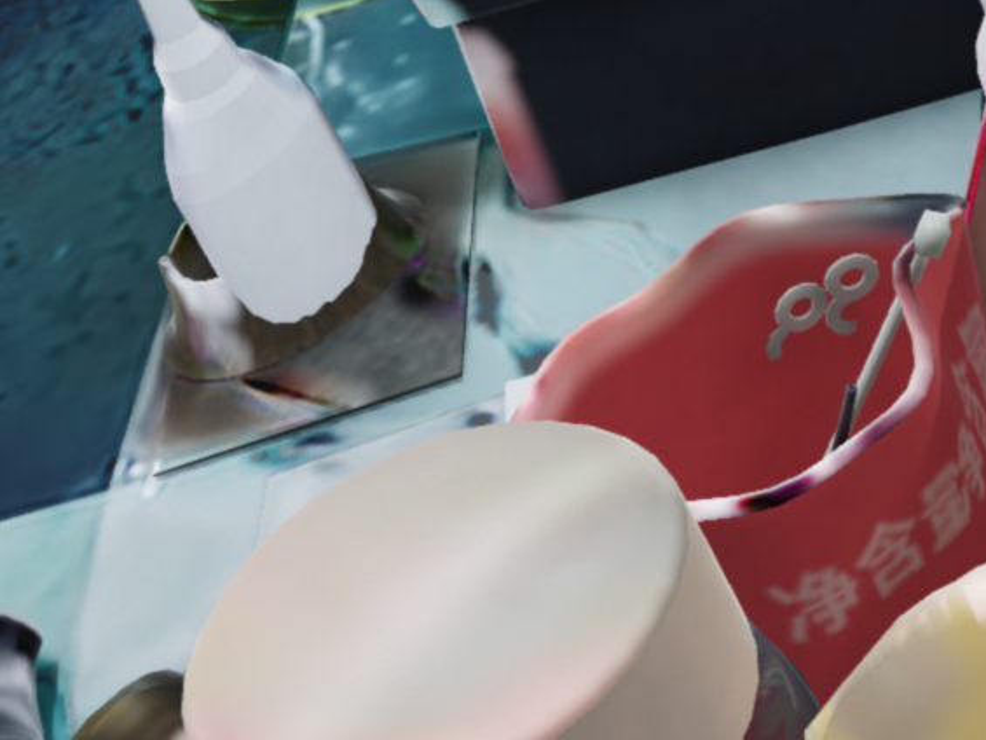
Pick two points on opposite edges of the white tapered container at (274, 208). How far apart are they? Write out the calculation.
True size ≈ 3.5 cm
Edge pixels: (185, 218), (335, 131)
Apparent size = √((335 − 185)² + (218 − 131)²) = 173 px
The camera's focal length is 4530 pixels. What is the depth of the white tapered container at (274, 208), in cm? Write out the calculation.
Distance = focal length × true size ÷ apparent size = 4530 × 3.5 ÷ 173 = 91.6 cm
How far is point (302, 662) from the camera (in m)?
0.523
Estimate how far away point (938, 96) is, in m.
0.870
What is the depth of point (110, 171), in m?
0.967
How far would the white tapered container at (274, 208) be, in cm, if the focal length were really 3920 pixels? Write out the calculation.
Distance = focal length × true size ÷ apparent size = 3920 × 3.5 ÷ 173 = 79.3 cm
